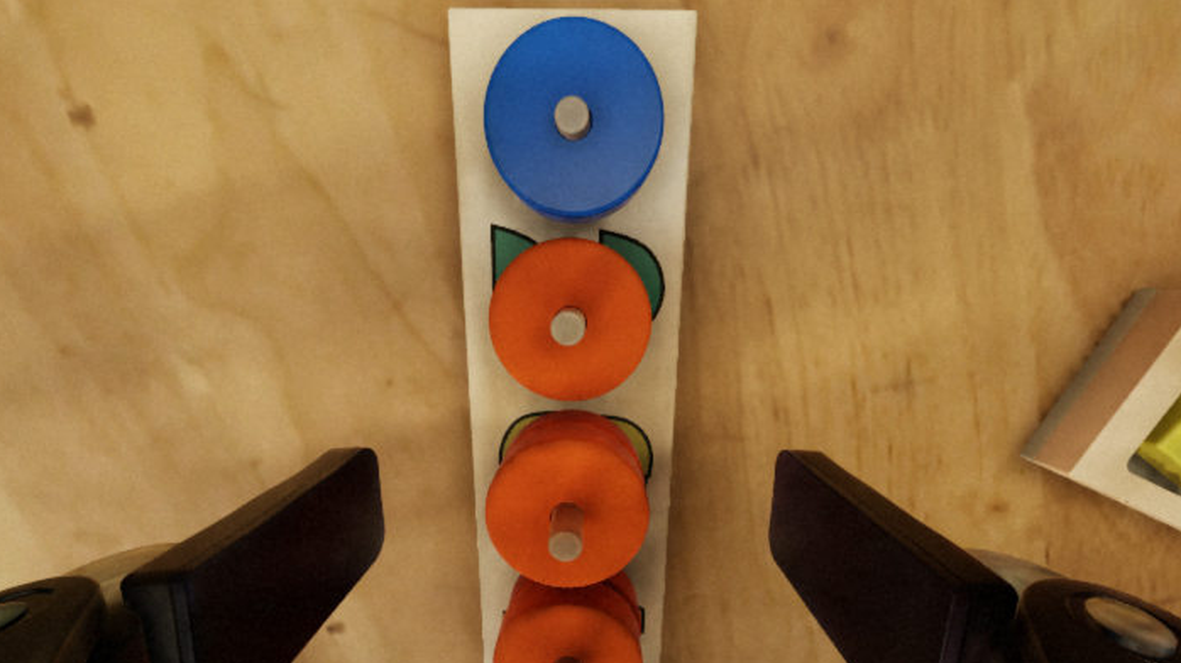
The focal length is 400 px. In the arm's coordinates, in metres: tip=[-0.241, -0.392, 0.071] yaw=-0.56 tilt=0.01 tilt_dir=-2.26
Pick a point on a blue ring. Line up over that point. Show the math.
Blue ring: pixel (564, 51)
Going straight down, the gripper lands at: (575, 456)
Offset right in the picture ≈ -0.001 m
Offset up in the picture ≈ 0.084 m
Picture right, in the arm's axes = (cos(yaw), sin(yaw)) = (cos(-0.56), sin(-0.56)) = (0.847, -0.531)
Picture up, in the arm's axes = (-sin(yaw), cos(yaw)) = (0.531, 0.847)
Move = offset right · picture right + offset up · picture up = -0.001 · (0.847, -0.531) + 0.084 · (0.531, 0.847) = (0.044, 0.072) m
Goal = tip + move = (-0.241, -0.392) + (0.044, 0.072) = (-0.197, -0.320) m
Length of the move = √(0.044² + 0.072²) = 0.084 m
Lined up already (within 0.02 m)? 0.084 ≥ 0.02, so no
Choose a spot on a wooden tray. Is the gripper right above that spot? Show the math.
Wooden tray: pixel (1129, 352)
Going straight down, the gripper lands at: (575, 456)
Offset right in the picture ≈ 0.145 m
Offset up in the picture ≈ 0.023 m
Picture right, in the arm's axes = (cos(yaw), sin(yaw)) = (cos(-0.56), sin(-0.56)) = (0.847, -0.531)
Picture up, in the arm's axes = (-sin(yaw), cos(yaw)) = (0.531, 0.847)
Move = offset right · picture right + offset up · picture up = 0.145 · (0.847, -0.531) + 0.023 · (0.531, 0.847) = (0.135, -0.058) m
Goal = tip + move = (-0.241, -0.392) + (0.135, -0.058) = (-0.106, -0.450) m
Length of the move = √(0.135² + (-0.058)²) = 0.147 m
Lined up (within 0.02 m)? 0.147 ≥ 0.02, so no
